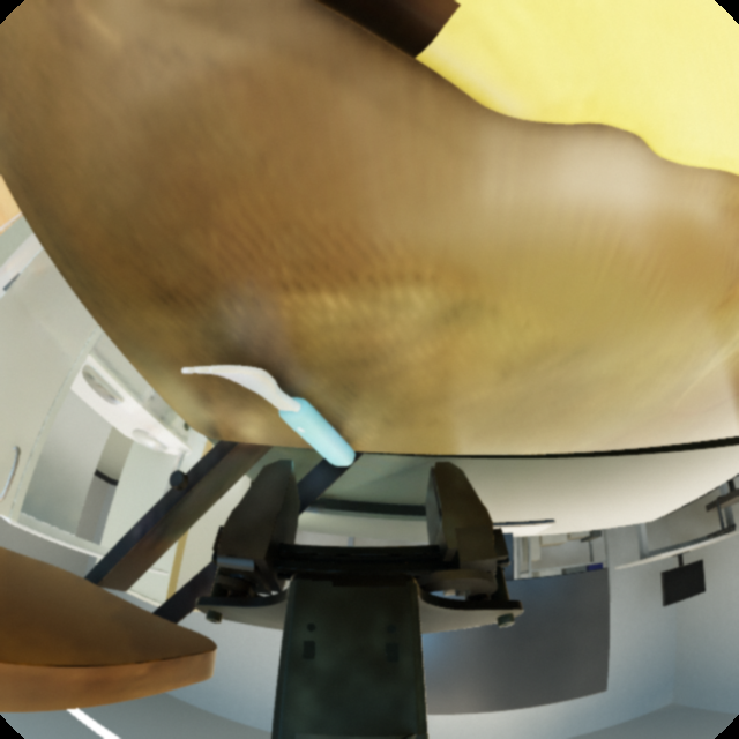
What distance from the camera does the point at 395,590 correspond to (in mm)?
64

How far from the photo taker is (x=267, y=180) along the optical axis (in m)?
0.068

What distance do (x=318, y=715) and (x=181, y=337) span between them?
0.402 feet

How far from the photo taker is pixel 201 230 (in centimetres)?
7.9

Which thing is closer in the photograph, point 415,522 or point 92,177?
point 92,177

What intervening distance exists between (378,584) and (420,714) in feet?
0.099

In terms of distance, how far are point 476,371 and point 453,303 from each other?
33mm

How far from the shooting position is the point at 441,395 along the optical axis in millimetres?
131

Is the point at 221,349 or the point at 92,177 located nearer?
the point at 92,177

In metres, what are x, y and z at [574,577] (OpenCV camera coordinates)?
(0.482, 0.490, 0.618)

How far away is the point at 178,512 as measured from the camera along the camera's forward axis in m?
0.176

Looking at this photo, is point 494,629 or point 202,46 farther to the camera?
point 494,629

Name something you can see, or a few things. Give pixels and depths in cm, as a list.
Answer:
- fork [333, 442]: 15.3 cm

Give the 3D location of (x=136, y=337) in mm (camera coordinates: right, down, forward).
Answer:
(-94, -13, 119)

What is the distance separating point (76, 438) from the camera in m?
0.803

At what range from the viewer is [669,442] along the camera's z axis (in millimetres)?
154

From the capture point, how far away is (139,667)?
6.2 cm

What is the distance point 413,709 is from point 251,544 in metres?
0.069
